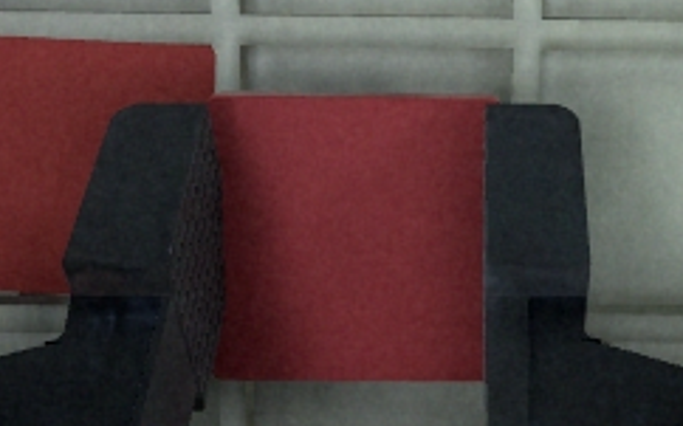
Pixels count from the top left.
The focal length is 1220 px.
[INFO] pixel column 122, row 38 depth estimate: 4.8 in
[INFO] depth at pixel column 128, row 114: 4.1 in
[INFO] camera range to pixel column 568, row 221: 3.6 in
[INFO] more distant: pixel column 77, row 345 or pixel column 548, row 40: pixel column 548, row 40
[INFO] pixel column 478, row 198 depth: 4.2 in
